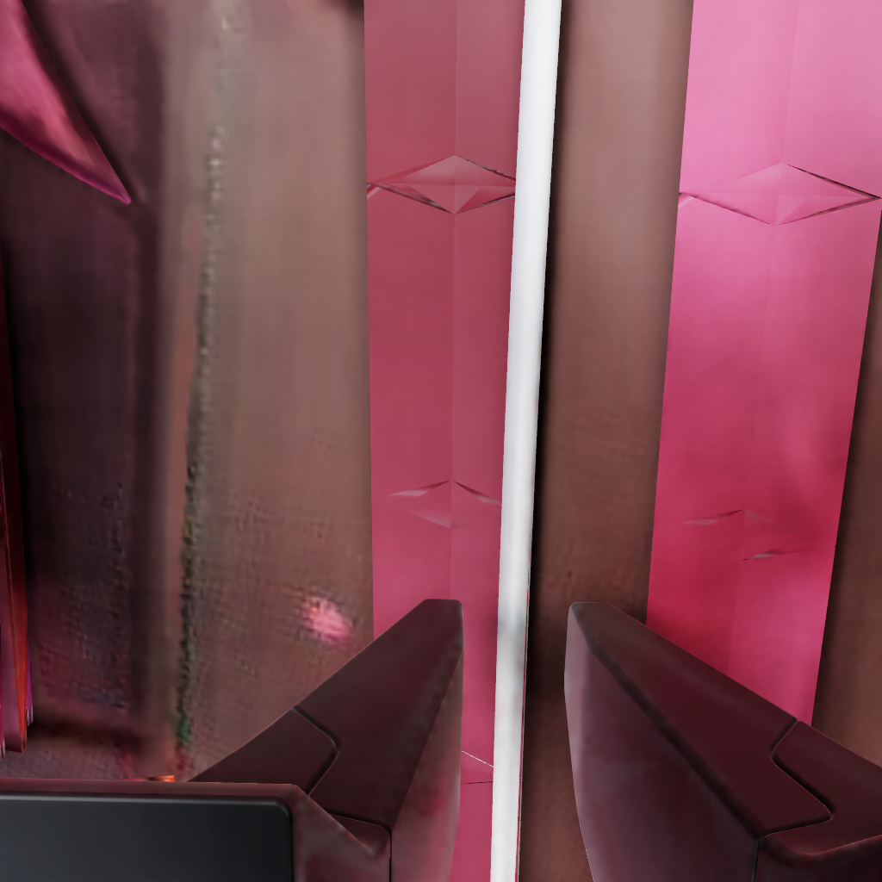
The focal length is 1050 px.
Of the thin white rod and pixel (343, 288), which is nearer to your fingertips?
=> the thin white rod
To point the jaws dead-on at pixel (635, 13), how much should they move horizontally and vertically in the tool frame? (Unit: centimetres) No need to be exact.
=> 1 centimeter right, 6 centimeters up
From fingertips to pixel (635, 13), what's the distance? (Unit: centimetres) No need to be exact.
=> 7 centimeters
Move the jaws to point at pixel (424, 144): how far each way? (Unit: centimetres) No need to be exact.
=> 1 centimeter to the left, 5 centimeters up
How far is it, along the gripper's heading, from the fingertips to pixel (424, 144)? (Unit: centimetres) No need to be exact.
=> 1 centimeter
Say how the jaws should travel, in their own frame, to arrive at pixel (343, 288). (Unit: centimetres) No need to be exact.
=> 2 centimeters left, 4 centimeters up, 2 centimeters forward
